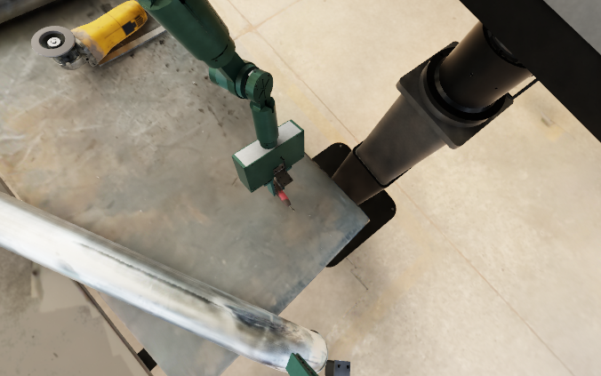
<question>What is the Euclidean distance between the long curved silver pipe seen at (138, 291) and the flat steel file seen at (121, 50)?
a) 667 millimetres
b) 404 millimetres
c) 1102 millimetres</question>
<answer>a)</answer>
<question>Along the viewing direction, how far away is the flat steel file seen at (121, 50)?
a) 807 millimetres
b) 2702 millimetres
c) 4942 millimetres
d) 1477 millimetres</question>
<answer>a)</answer>
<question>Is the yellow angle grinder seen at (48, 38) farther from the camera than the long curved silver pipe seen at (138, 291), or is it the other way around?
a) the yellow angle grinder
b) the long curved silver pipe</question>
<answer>a)</answer>
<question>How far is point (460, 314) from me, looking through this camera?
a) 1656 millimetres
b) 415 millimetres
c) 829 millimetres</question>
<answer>a)</answer>
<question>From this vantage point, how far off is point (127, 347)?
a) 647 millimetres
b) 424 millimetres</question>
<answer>a)</answer>
